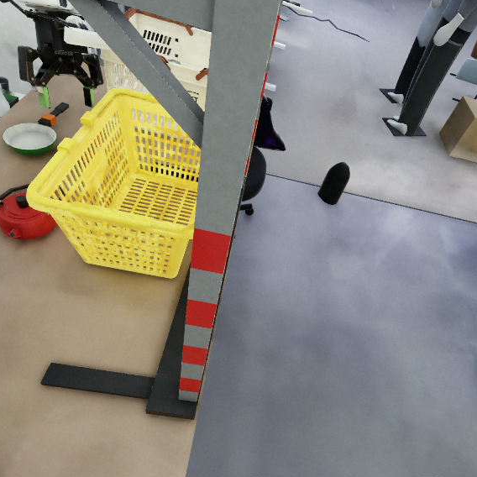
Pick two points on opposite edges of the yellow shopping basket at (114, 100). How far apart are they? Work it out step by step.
Actual size ≈ 28.0 cm
Edges: (75, 134), (186, 247)
Size in pixels = √((186 - 75)² + (247 - 134)²) = 158 px
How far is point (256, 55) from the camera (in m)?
0.176
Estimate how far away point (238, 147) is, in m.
0.215
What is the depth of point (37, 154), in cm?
82.0
